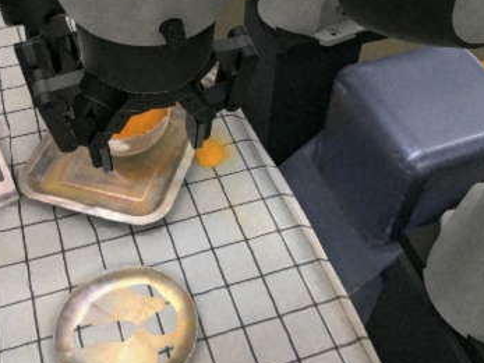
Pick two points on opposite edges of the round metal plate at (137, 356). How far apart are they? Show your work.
True span ≈ 14.0 cm
Edges: (53, 332), (197, 332)
Span in pixels = 197 - 53 = 144 px
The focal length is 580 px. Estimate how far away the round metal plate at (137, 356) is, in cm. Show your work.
Depth = focal length * true span / span in pixels = 580 * 14.0 / 144 = 56.4 cm
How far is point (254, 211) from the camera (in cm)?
66.3
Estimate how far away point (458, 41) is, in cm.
18.4
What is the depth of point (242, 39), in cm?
36.1
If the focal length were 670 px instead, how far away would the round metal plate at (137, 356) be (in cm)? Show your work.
Depth = focal length * true span / span in pixels = 670 * 14.0 / 144 = 65.1 cm
